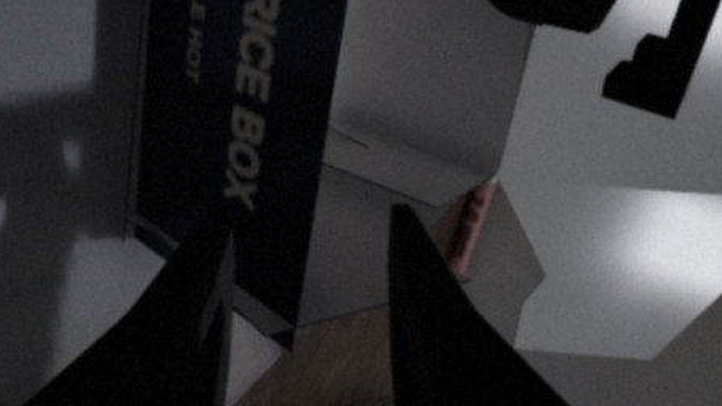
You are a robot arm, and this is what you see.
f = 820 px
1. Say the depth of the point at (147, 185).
Roughly 170mm from the viewpoint.
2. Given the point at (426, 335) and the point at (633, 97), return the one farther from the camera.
My answer is the point at (633, 97).
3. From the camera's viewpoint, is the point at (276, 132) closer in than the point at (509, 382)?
no
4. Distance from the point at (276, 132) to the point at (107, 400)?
About 63mm.
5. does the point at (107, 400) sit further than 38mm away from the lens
yes
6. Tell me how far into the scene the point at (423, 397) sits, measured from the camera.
I'd say 97mm.
